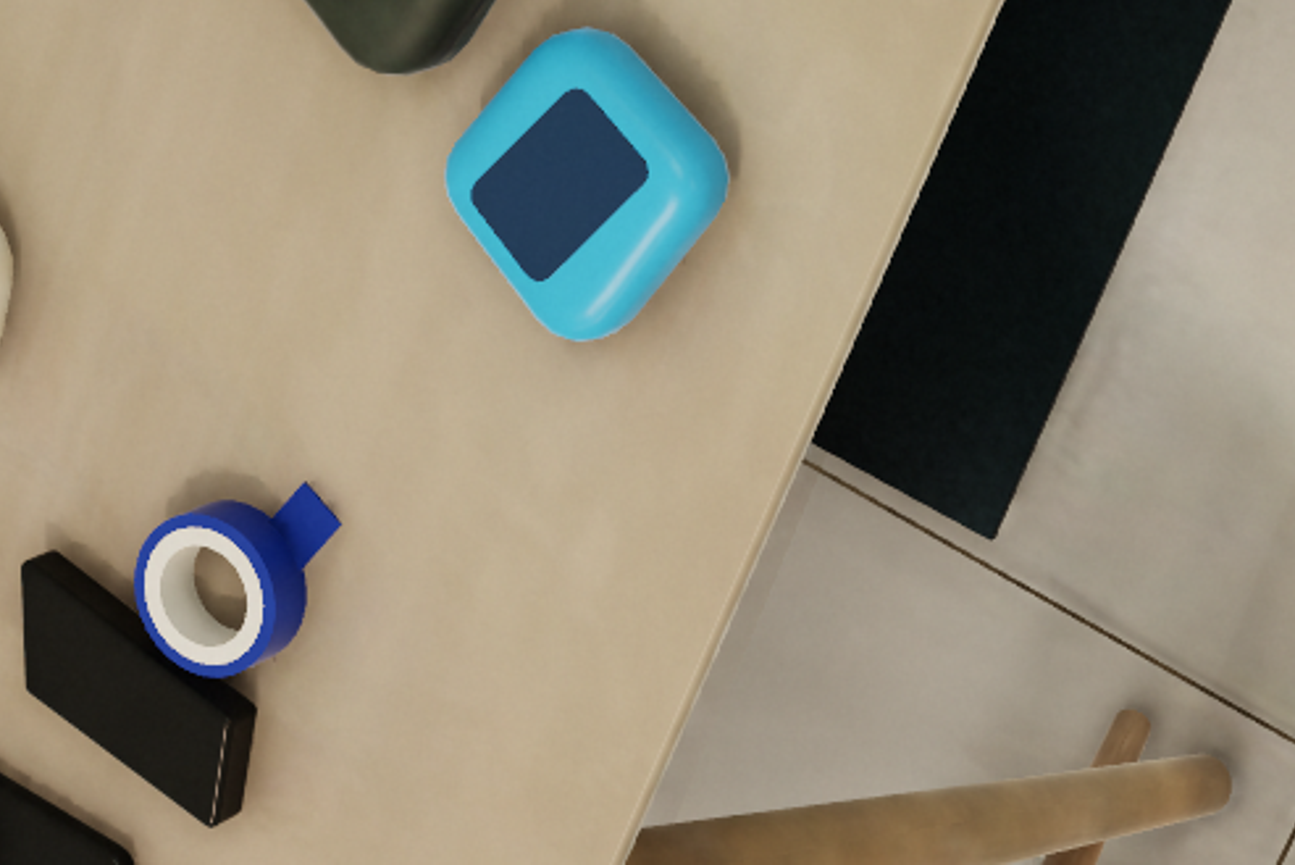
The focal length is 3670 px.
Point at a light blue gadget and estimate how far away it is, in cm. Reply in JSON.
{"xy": [579, 143], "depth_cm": 98.9}
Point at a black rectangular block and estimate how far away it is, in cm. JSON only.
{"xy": [135, 721], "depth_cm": 110.7}
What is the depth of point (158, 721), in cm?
110.3
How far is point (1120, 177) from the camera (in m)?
1.746
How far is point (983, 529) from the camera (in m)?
1.813
